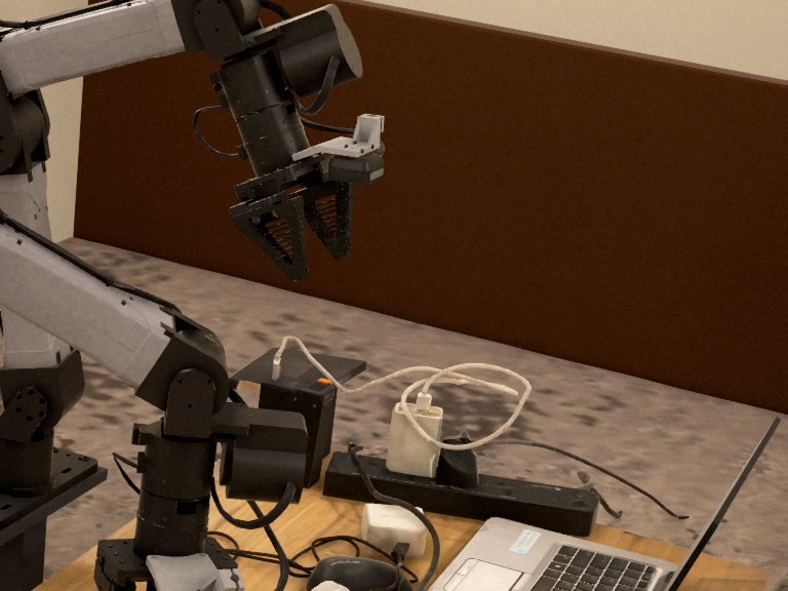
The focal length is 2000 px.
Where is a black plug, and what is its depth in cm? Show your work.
Position in the image: (457, 474)
Edge pixels: (437, 468), (477, 468)
Apparent size = 477 - 437 = 40 px
Actual size ~ 4.3 cm
Distance = focal length * actual size / apparent size = 2000 * 4.3 / 40 = 215.0 cm
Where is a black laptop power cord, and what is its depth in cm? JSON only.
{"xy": [355, 448], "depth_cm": 215.6}
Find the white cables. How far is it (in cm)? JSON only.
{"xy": [450, 446], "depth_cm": 206.6}
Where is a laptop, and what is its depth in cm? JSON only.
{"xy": [500, 560], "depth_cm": 200.1}
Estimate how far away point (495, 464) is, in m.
2.795
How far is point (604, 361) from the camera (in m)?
3.214
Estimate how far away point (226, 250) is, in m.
3.444
